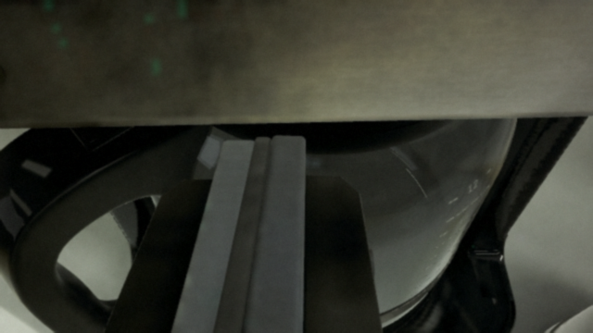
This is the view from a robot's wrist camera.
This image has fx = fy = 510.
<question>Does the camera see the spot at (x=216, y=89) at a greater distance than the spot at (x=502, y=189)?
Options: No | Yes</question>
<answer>No</answer>
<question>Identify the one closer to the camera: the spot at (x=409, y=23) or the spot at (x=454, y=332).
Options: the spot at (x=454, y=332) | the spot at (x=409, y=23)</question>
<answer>the spot at (x=409, y=23)</answer>
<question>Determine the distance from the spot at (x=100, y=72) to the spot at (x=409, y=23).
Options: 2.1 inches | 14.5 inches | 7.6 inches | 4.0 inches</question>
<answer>2.1 inches</answer>
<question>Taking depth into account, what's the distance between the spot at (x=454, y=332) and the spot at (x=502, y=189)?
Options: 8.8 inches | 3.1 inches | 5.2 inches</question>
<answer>3.1 inches</answer>
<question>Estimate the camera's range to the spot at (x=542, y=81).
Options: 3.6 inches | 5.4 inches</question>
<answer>3.6 inches</answer>
